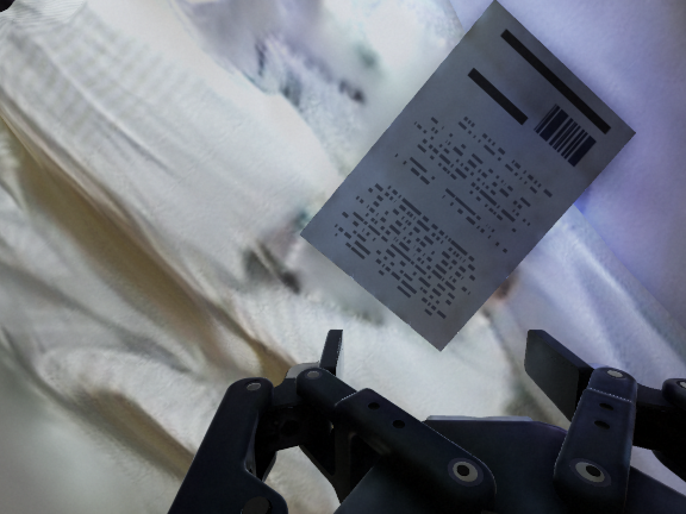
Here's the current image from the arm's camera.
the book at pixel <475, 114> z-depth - 20.9 cm
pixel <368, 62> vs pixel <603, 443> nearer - Pixel <603, 443>
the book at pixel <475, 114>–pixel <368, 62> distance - 7.9 cm
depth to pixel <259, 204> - 23.1 cm
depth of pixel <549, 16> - 21.7 cm
